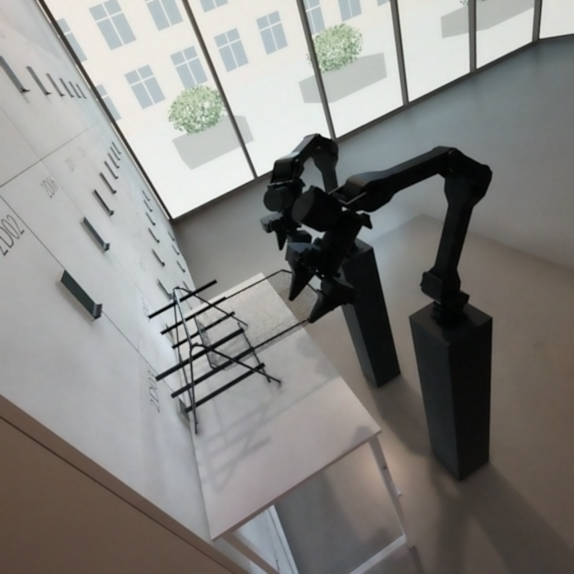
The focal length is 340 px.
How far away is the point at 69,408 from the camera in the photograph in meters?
0.468

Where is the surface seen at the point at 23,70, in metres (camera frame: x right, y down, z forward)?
(-0.966, -0.795, 1.242)

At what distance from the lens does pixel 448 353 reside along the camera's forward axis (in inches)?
32.71

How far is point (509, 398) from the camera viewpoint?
55.52 inches

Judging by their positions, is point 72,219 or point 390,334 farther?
point 390,334

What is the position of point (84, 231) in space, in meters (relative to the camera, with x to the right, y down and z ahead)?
(-0.557, -0.154, 0.933)

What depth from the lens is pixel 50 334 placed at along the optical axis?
51.8 cm

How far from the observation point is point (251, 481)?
71.8 cm

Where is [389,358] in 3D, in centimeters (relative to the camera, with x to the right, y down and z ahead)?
(47.9, 33.3, 157.8)

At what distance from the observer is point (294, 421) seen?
794 mm

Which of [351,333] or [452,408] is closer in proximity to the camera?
[452,408]

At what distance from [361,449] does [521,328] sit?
3.198ft

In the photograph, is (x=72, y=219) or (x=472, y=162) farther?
(x=72, y=219)

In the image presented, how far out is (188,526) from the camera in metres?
0.612

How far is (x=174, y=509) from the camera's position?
596mm

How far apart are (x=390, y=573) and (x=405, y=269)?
1.631 metres

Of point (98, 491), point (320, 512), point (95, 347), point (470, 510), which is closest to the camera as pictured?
point (98, 491)

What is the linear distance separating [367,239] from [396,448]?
5.496ft

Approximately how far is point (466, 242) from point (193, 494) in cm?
221.6

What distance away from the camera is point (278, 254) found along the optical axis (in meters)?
2.986

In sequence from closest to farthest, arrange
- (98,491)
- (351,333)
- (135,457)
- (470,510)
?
1. (98,491)
2. (135,457)
3. (470,510)
4. (351,333)

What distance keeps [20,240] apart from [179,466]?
527 mm

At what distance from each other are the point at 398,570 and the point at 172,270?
1.865 m
